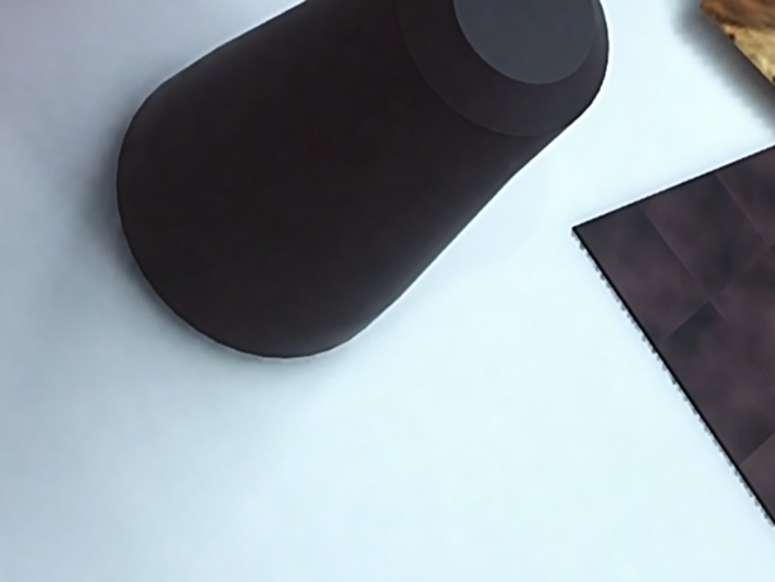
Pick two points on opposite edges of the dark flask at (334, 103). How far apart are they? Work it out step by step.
Real size ≈ 7.8 cm
Opposite edges: (256, 25), (462, 231)
Size in the image = √((462 - 256)² + (231 - 25)²) = 291 px
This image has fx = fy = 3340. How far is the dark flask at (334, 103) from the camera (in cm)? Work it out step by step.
Distance = focal length × real size / size in the image = 3340 × 7.8 / 291 = 89.5 cm
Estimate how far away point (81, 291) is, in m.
0.922
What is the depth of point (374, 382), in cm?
96.2
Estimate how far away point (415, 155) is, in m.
0.838
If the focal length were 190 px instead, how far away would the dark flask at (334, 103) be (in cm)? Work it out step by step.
Distance = focal length × real size / size in the image = 190 × 7.8 / 291 = 5.1 cm
